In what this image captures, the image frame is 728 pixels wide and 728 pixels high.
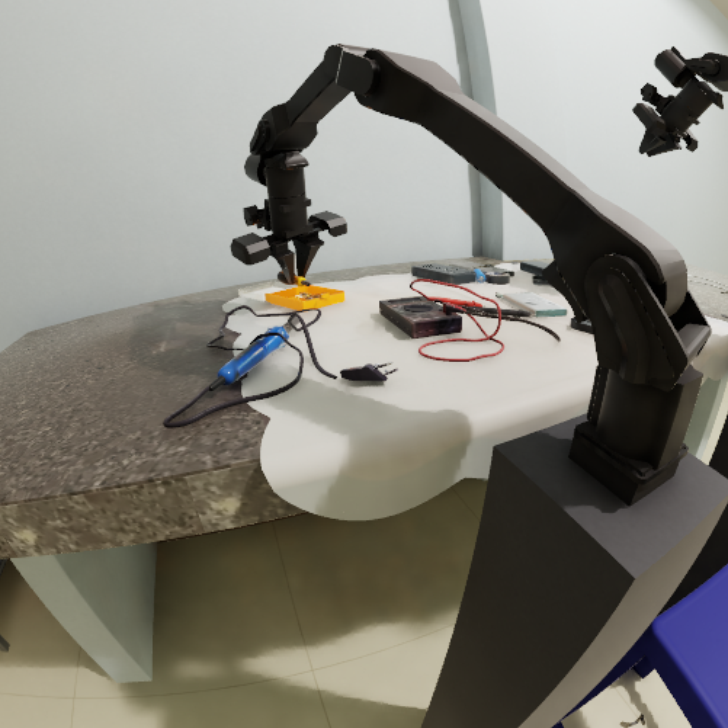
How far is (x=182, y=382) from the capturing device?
40.5 centimetres

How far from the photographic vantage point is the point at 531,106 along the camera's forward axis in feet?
3.024

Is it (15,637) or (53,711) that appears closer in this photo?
(53,711)

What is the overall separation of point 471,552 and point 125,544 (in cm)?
101.9

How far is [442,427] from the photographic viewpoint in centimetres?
30.9

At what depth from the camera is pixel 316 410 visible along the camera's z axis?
1.099 ft

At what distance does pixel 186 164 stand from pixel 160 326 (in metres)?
0.426

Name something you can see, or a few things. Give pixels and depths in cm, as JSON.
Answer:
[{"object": "blue stool", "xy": [690, 629], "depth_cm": 33.1}, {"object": "black multimeter", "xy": [423, 320], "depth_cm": 48.3}, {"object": "soldering iron", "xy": [236, 369], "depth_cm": 38.9}]

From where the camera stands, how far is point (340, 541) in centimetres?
112.4

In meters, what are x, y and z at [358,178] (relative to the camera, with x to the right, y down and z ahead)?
(-0.006, -0.466, 0.945)

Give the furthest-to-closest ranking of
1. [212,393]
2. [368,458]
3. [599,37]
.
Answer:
[599,37], [212,393], [368,458]

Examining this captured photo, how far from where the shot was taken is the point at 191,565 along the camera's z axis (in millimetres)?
1013

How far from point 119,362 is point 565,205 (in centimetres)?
53.7

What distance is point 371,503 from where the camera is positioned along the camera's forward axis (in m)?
0.303

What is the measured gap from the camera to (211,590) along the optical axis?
934mm

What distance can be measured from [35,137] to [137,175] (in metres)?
0.297

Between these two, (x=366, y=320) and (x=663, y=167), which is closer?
(x=366, y=320)

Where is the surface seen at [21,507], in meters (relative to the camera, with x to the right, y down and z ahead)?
(-0.260, 0.109, 0.216)
